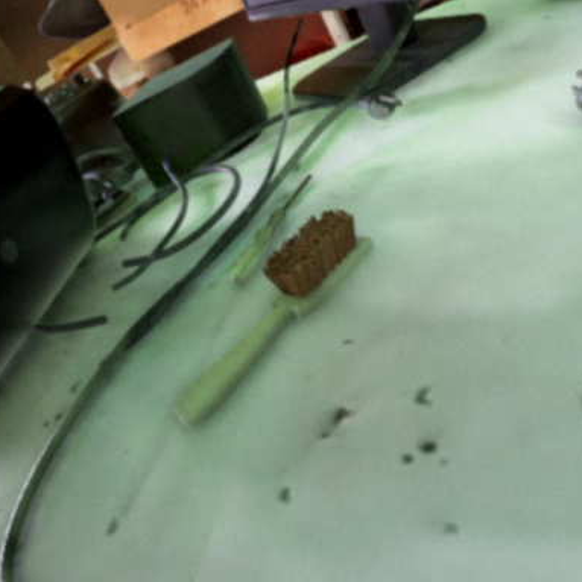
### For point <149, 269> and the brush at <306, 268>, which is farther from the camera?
point <149, 269>

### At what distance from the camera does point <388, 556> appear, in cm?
19.4

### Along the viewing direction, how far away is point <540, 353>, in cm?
23.4

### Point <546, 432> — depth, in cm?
20.7

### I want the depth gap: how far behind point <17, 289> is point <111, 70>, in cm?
121.5

